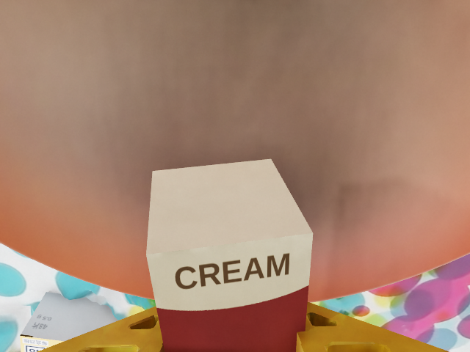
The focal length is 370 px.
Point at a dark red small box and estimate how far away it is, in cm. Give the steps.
Pixel: (217, 283)
Endpoints: (146, 255), (311, 255)
Apparent span = 311 − 146 = 165 px
True span ≈ 2.7 cm
Distance = focal length × true span ÷ apparent span = 370 × 2.7 ÷ 165 = 6.1 cm
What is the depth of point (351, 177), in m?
0.135
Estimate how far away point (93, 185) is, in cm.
13.6
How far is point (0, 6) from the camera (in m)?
0.108
